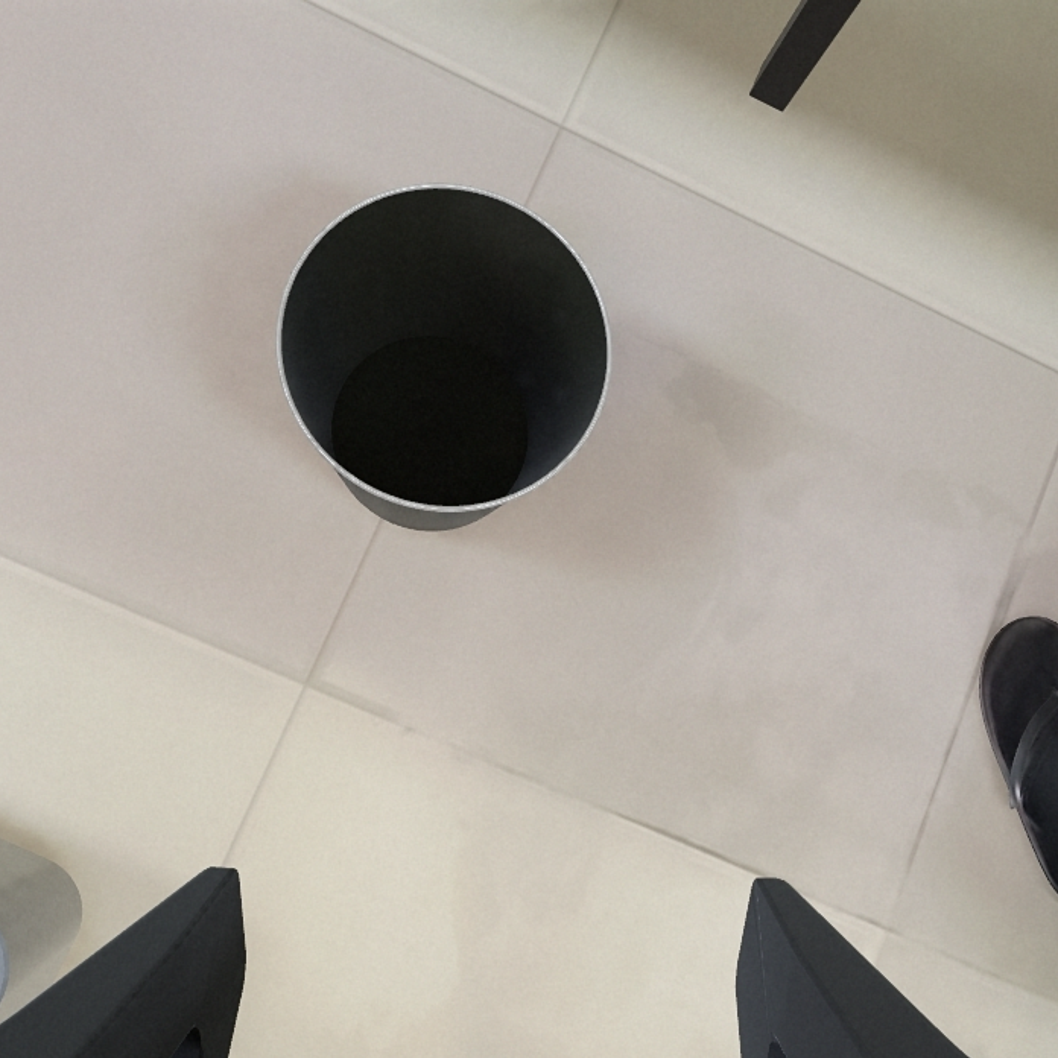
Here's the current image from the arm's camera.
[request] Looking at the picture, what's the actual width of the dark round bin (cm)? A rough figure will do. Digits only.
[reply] 27
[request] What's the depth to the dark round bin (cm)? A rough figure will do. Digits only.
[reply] 107
